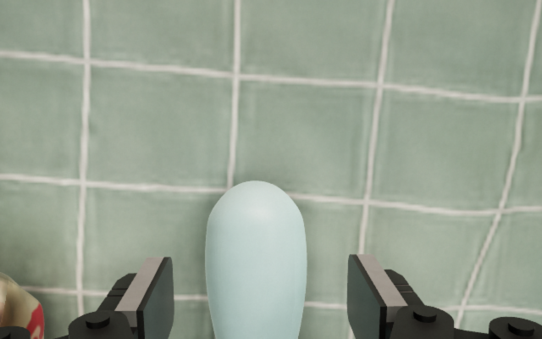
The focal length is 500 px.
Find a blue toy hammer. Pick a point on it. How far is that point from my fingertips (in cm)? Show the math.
Where the fingertips would meet: at (261, 289), depth ~ 15.0 cm
Blue toy hammer: at (246, 292), depth ~ 14.0 cm
Ahead = object depth - fingertip depth = 14.0 - 15.0 = -1.0 cm
Right of the fingertips ~ -0.4 cm
Down from the fingertips ~ -0.1 cm
Straight-line distance = sqrt(ahead**2 + right**2 + down**2) = sqrt((-1.0)**2 + (-0.4)**2 + (-0.1)**2) = 1.1 cm
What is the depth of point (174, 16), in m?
0.155
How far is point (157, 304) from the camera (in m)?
0.128
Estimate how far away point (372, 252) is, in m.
0.173
